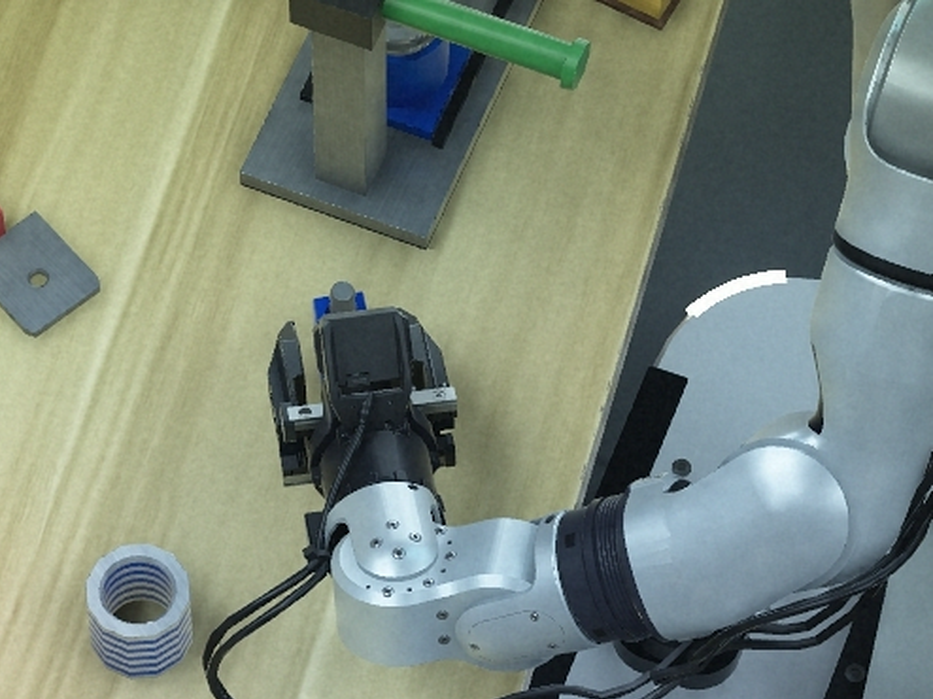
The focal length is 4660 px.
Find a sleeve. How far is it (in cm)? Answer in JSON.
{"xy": [169, 631], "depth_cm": 207.5}
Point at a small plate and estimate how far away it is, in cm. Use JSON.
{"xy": [33, 310], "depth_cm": 219.3}
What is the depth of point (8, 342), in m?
2.191
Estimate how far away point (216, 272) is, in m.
2.208
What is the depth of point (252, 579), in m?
2.131
